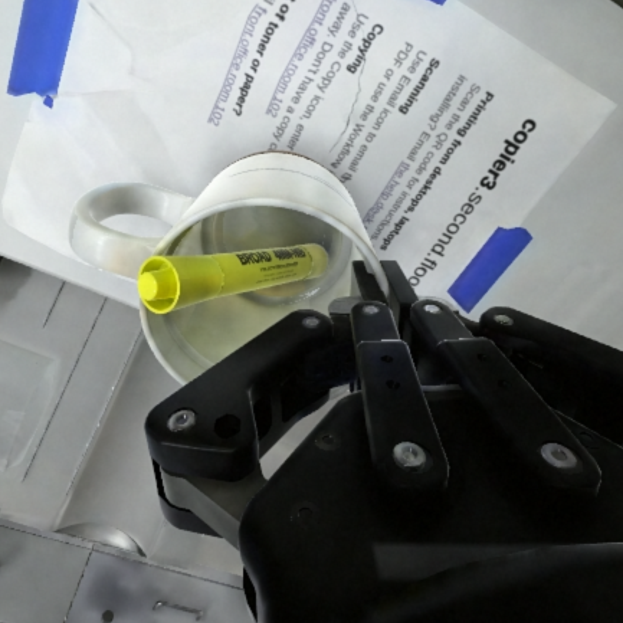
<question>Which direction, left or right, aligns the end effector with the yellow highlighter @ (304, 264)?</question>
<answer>Left.</answer>
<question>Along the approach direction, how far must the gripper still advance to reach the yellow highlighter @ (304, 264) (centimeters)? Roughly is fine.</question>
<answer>Estimated 3 cm.</answer>
